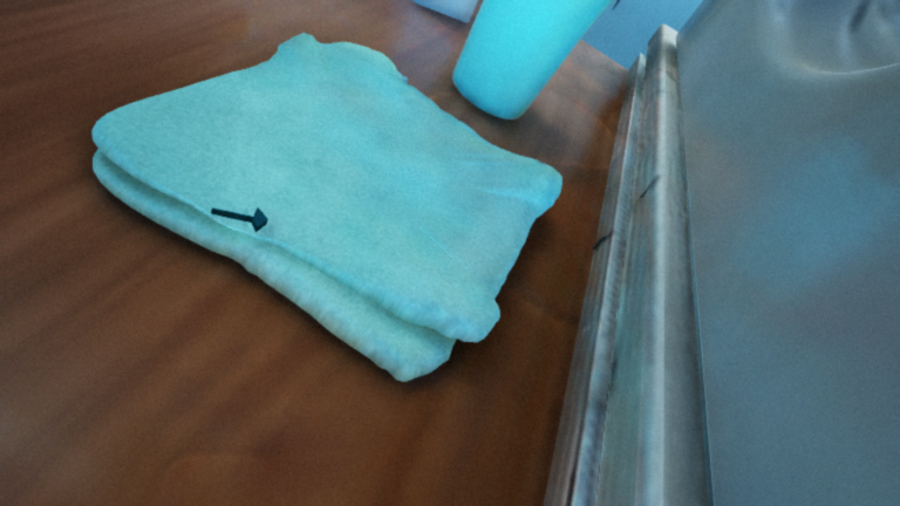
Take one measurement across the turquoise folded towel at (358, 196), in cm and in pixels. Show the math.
Physical size ≈ 10.2 cm
Endpoints: (187, 85), (500, 288)
Size in the image = √((500 - 187)² + (288 - 85)²) = 373 px
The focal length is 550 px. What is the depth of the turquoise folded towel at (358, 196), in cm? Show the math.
Distance from the camera = focal length × physical size / size in the image = 550 × 10.2 / 373 = 15.0 cm
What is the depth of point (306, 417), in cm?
11.3
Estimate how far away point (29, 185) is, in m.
0.120
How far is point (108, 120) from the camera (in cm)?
12.8
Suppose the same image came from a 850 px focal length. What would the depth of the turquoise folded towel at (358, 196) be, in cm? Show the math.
Distance from the camera = focal length × physical size / size in the image = 850 × 10.2 / 373 = 23.2 cm
